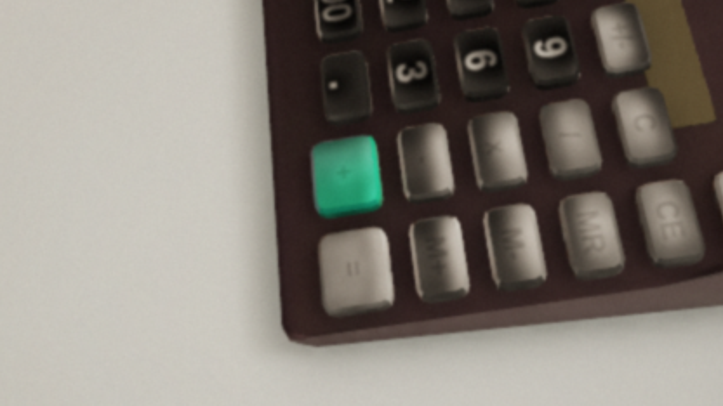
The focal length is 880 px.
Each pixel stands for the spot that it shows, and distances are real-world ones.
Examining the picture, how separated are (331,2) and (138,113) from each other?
2.17 inches

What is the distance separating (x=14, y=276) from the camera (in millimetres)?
201

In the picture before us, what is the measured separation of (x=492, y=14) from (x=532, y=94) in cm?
2.4

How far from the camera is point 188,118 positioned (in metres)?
0.218

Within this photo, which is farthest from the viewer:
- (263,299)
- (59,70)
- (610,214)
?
(59,70)

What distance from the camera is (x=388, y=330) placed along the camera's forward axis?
183mm

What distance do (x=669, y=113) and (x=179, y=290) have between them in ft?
0.376

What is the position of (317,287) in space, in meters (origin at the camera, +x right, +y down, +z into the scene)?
(-0.009, 0.018, 0.186)

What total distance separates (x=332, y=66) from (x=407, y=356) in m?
0.068

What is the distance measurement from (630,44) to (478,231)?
5.4 centimetres

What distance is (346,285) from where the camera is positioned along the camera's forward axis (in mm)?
182

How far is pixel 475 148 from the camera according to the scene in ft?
0.621

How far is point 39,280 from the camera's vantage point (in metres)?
0.201

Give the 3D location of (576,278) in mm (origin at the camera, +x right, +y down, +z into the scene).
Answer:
(43, 15, 177)

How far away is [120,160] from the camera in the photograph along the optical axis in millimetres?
214

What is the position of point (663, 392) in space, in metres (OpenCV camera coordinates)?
(0.065, 0.041, 0.187)

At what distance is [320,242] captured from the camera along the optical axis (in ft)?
0.613

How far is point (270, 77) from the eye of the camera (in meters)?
0.211

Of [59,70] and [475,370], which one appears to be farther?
[59,70]

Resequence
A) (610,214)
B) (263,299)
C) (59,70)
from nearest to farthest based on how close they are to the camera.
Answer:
1. (610,214)
2. (263,299)
3. (59,70)

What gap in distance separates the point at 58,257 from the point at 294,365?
0.061 meters

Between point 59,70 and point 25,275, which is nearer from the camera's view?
point 25,275
